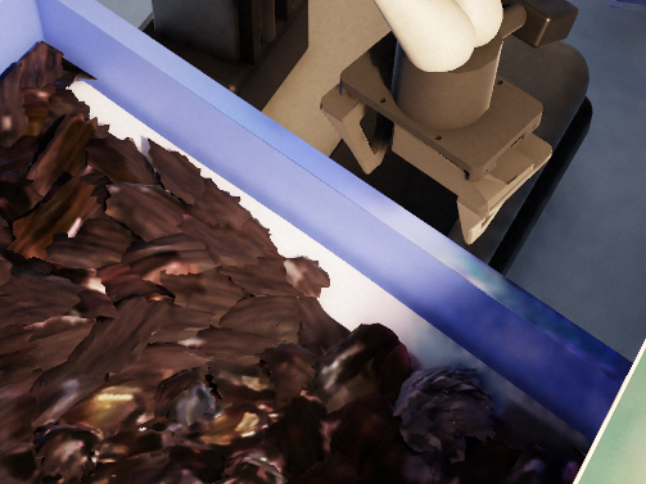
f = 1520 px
What is the depth value of the spot at pixel (642,120)?
186.3 cm
Estimate depth: the spot at pixel (554,206).
178.7 cm
Guess how far the spot at pixel (19,362) is from the lens.
109.0 cm
Looking at this photo, is the spot at pixel (244,429) farther from the camera than the spot at pixel (360,37)? (Y/N)
N
Depth of the spot at pixel (170,107) from the viewer?
118.0 cm
Depth to the spot at pixel (123,242), please.
114.8 cm
How far do you reckon the spot at pixel (170,107) is from the spot at pixel (554,206)?
72.4 cm
